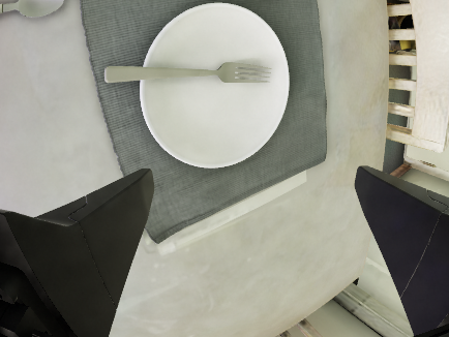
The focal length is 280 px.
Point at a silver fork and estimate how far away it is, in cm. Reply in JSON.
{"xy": [123, 73], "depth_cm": 25.2}
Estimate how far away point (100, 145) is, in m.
0.29
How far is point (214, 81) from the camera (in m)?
0.33
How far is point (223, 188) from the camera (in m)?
0.39
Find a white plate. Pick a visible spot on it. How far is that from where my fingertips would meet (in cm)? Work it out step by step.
Where the fingertips would meet: pixel (256, 180), depth ≈ 11.3 cm
White plate: pixel (240, 110), depth ≈ 35.8 cm
Ahead = object depth - fingertip depth = 35.8 - 11.3 = 24.5 cm
Right of the fingertips ≈ -0.5 cm
Down from the fingertips ≈ -5.1 cm
Distance = √(ahead² + right² + down²) = √(24.5² + (-0.5)² + (-5.1)²) = 25.0 cm
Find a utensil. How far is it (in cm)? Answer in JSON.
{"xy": [43, 0], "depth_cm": 21.3}
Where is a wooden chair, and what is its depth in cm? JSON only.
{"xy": [432, 134], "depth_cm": 55.9}
